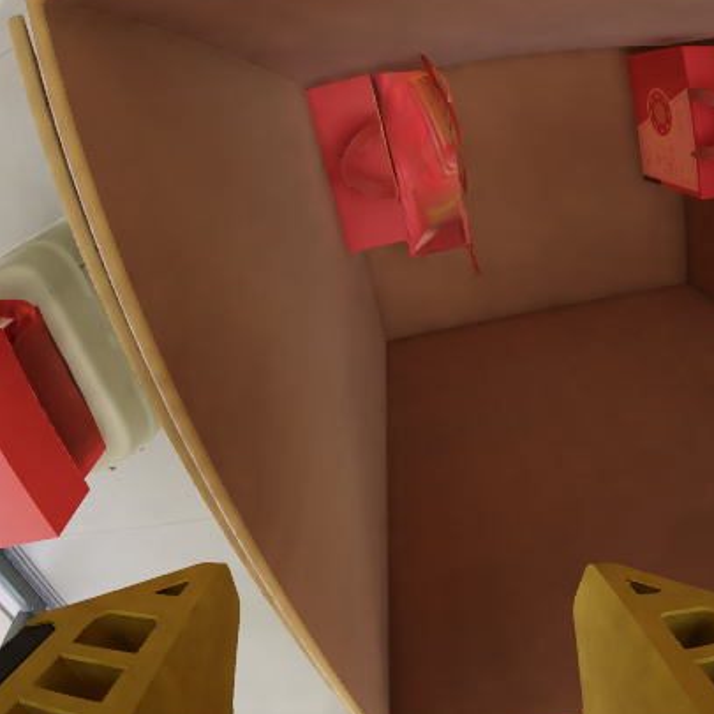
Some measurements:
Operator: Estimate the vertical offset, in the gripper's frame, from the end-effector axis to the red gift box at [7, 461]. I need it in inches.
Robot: Move the gripper 3.6 inches down.
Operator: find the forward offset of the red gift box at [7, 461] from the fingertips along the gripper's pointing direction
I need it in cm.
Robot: Around 15.4 centimetres forward.
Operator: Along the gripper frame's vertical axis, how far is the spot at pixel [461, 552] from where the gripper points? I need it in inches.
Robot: It's 7.1 inches down in the gripper's frame.
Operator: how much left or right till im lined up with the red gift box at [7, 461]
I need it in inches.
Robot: Looks like 9.9 inches left.
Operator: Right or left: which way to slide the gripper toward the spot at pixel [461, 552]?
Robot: Right for the spot at pixel [461, 552].
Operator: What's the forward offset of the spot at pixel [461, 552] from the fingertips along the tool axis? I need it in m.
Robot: Estimated 0.185 metres.
